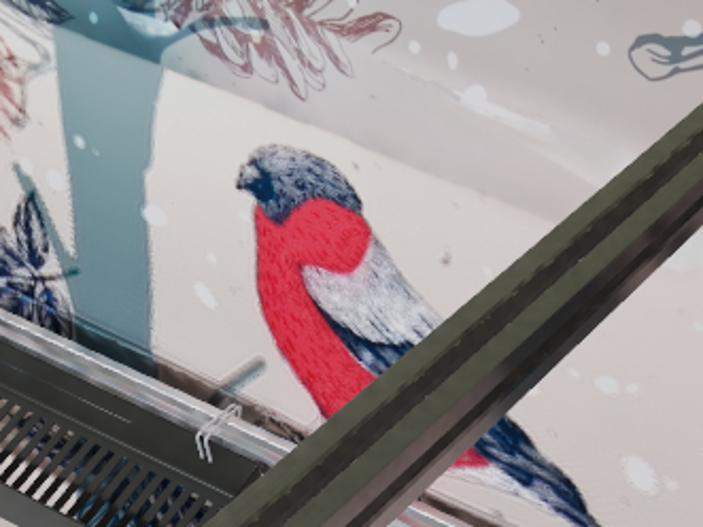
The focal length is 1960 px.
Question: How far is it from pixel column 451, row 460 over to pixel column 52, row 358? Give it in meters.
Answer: 1.00 metres

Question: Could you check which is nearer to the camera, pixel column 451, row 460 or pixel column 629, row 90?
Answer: pixel column 451, row 460

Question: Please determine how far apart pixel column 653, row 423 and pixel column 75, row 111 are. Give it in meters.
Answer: 0.54 metres

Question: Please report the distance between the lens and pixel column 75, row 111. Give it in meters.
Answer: 1.61 metres

